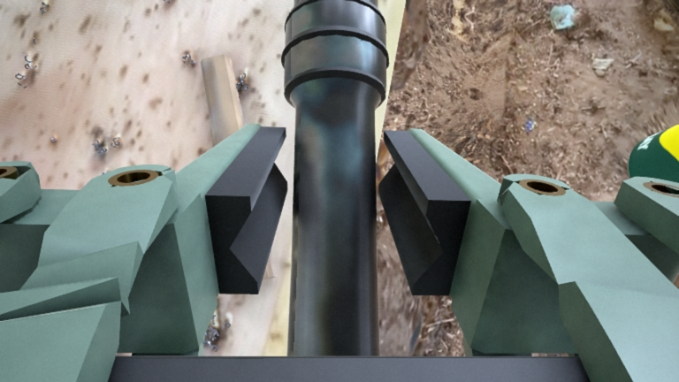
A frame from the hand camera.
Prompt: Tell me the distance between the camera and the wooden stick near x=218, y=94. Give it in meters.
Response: About 0.159 m

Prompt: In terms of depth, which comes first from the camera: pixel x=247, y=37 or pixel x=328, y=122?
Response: Pixel x=328, y=122

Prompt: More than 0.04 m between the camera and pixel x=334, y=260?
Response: Yep

